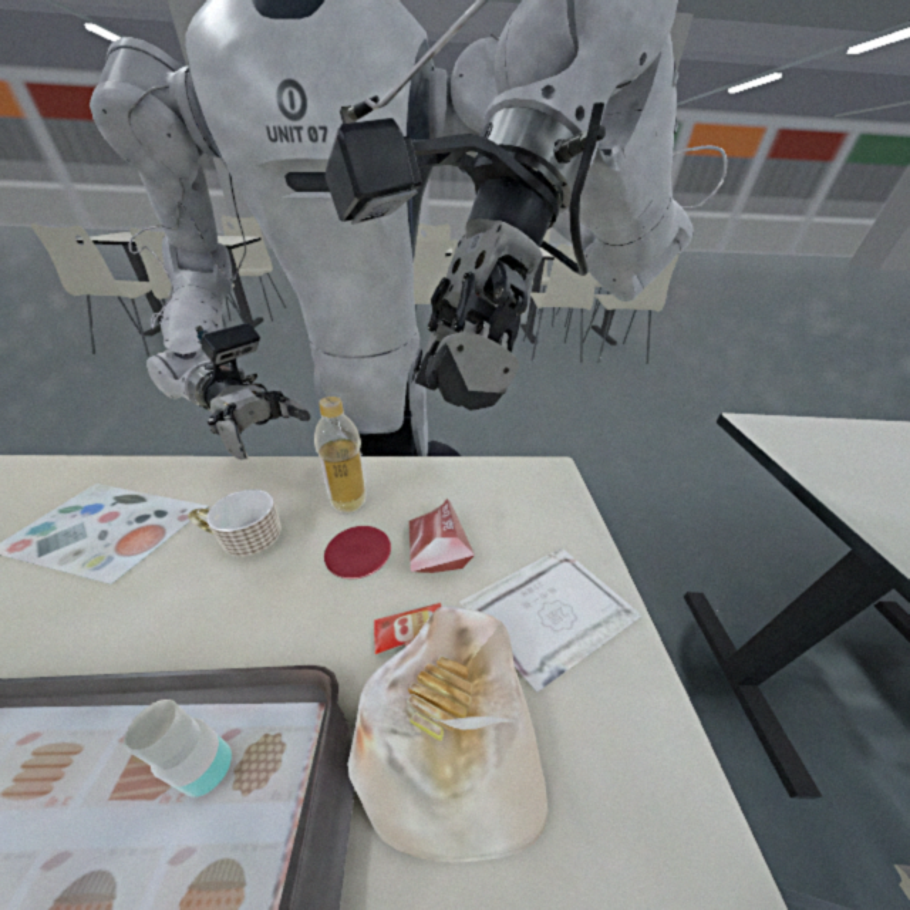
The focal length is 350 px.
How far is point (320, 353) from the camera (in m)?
0.684
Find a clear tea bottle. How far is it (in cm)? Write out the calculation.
Position in the image: (343, 474)
Edge pixels: (321, 465), (360, 460)
Span in the image = √((360 − 321)² + (465 − 460)²) = 39 px
Actual span ≈ 5.5 cm
Distance from the camera = focal length × actual span ÷ span in the image = 350 × 5.5 ÷ 39 = 49.4 cm
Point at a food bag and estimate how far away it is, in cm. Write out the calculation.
Position in the image: (425, 815)
Edge pixels: (349, 757), (530, 719)
Span in the image = √((530 − 349)² + (757 − 719)²) = 185 px
Actual span ≈ 15.1 cm
Distance from the camera = focal length × actual span ÷ span in the image = 350 × 15.1 ÷ 185 = 28.6 cm
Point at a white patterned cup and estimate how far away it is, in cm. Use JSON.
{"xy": [246, 528], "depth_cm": 44.7}
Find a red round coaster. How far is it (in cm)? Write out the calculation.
Position in the image: (354, 559)
Edge pixels: (324, 553), (391, 553)
Span in the image = 391 − 324 = 67 px
Actual span ≈ 9.3 cm
Distance from the camera = focal length × actual span ÷ span in the image = 350 × 9.3 ÷ 67 = 48.6 cm
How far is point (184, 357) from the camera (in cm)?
57.1
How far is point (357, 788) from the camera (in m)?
0.266
